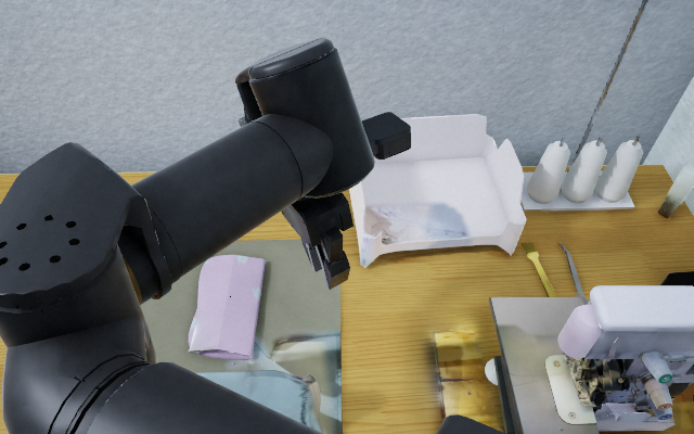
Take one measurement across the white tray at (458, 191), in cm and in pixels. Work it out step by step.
Actual span ~ 26.2 cm
Opposite edges: (350, 196), (523, 180)
Span in the image = sqrt((523 - 350)**2 + (196 - 180)**2) = 174 px
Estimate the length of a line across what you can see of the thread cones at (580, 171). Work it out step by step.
Actual span ~ 15.7 cm
Opposite edges: (534, 171), (635, 171)
Span in the image = 635 - 534 = 101 px
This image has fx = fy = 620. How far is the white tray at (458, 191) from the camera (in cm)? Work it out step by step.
Distance = focal length * actual span / span in the image = 620 * 26.2 / 174 = 93.4 cm
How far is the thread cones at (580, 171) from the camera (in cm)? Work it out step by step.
Distance = focal length * actual span / span in the image = 620 * 15.7 / 101 = 96.4 cm
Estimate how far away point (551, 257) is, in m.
0.978
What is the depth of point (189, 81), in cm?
99.1
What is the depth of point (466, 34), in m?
0.954
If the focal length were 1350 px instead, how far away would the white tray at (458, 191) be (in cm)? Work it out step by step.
Distance = focal length * actual span / span in the image = 1350 * 26.2 / 174 = 203.3 cm
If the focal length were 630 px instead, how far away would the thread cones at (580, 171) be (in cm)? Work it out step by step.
Distance = focal length * actual span / span in the image = 630 * 15.7 / 101 = 97.9 cm
